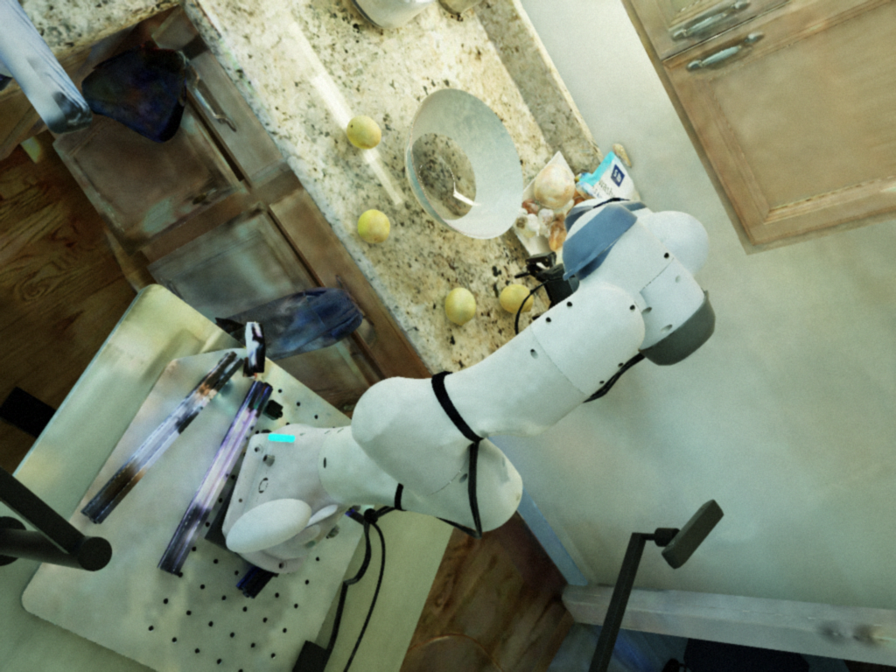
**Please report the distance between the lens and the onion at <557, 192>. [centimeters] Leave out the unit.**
173

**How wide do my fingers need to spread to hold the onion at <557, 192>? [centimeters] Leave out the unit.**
9

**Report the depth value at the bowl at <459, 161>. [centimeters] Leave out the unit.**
165

